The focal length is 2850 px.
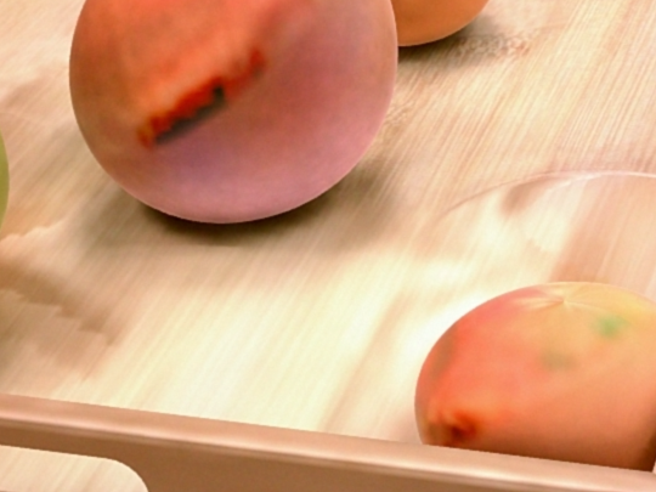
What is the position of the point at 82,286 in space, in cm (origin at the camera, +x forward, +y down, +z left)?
(64.6, 0.9, 5.6)

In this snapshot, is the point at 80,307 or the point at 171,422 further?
the point at 80,307

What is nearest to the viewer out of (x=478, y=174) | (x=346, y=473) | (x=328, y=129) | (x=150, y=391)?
(x=346, y=473)

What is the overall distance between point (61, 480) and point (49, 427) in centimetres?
4.5

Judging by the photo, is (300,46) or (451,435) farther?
(300,46)

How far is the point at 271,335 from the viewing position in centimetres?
62.3

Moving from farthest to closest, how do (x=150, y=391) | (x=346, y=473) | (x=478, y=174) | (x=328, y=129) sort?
(x=478, y=174) > (x=328, y=129) > (x=150, y=391) > (x=346, y=473)

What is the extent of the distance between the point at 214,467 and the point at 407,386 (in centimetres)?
8.7

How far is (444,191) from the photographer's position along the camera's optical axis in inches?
26.83

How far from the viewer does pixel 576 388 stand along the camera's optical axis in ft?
1.729

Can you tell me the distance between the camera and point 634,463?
0.531 meters

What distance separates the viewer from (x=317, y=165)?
64.9 cm

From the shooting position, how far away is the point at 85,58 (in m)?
0.647

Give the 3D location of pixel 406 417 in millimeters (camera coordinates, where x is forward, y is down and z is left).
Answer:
(590, 35, -16)

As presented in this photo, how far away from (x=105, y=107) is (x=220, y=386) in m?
0.078

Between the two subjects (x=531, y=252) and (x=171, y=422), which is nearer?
(x=171, y=422)

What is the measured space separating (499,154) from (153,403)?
138mm

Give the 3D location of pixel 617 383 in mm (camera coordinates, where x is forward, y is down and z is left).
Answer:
(528, 25, -54)

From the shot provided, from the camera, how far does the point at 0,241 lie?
66.7cm

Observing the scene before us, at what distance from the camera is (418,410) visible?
0.550 m

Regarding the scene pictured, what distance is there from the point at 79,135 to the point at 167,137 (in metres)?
0.083

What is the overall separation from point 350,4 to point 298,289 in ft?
0.214

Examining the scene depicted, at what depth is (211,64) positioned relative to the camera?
0.629 meters
